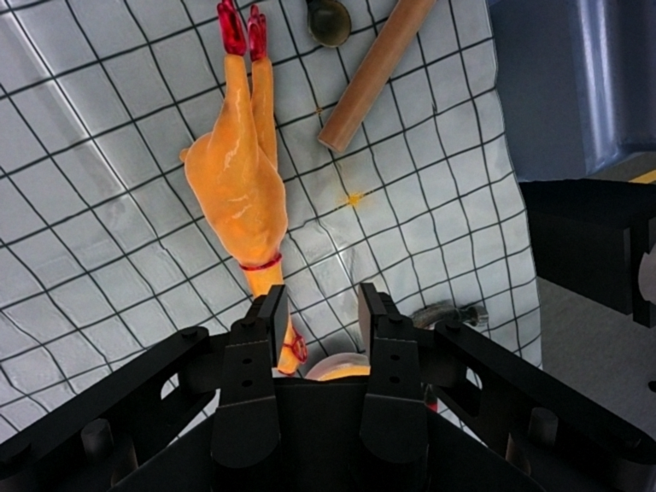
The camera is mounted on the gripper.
Pixel 398,144 and the orange rubber chicken @ 245,175 are sixteen centimetres apart.
In this photo, of the dark spoon @ 332,15 and pixel 398,144, the one closer to the camera is the dark spoon @ 332,15.
In terms of distance to the camera, between the orange rubber chicken @ 245,175 and the wooden rolling pin @ 365,94 the larger belongs to the wooden rolling pin.
Pixel 273,207 is at a depth of twenty-six centimetres.
Between pixel 618,300 and pixel 383,48, the greater distance from the camera belongs to pixel 618,300.
The z-distance from the camera to pixel 606,67 is thirty-nine centimetres.
The Euclidean distance from the wooden rolling pin @ 365,94 to the dark spoon @ 332,15 measures seven centimetres.
The distance between the lens and pixel 289,219 is thirty-one centimetres.
